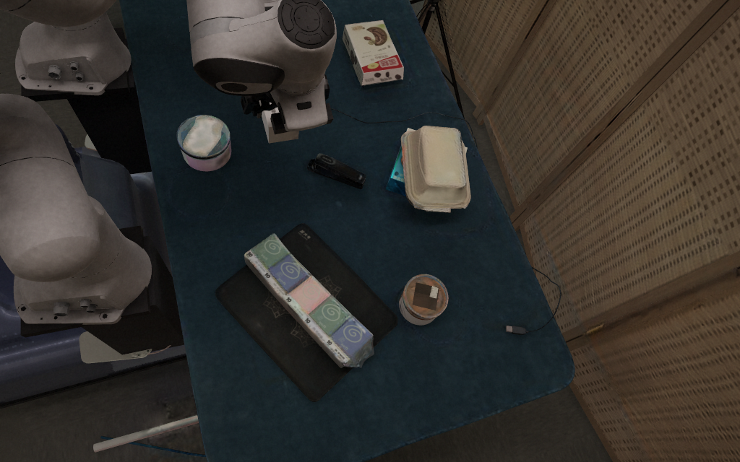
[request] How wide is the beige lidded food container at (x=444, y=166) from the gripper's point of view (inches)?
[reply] 5.5 in
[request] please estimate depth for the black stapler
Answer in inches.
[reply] 42.0 in
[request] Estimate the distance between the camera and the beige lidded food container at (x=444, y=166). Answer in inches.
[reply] 39.9 in
